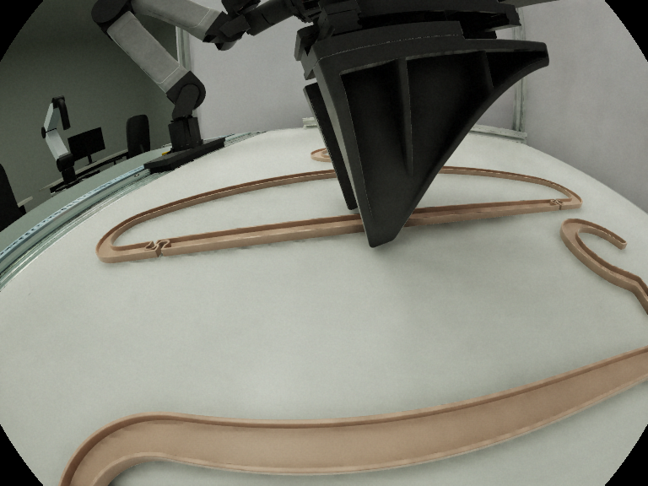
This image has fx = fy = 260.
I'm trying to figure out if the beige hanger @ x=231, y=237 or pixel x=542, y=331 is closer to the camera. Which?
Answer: pixel x=542, y=331
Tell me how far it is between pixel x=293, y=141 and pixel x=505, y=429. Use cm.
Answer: 46.6
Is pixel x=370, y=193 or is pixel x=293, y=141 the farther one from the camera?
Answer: pixel x=293, y=141
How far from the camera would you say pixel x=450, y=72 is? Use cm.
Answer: 7.5
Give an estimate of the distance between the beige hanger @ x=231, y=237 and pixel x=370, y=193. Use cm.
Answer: 7.7
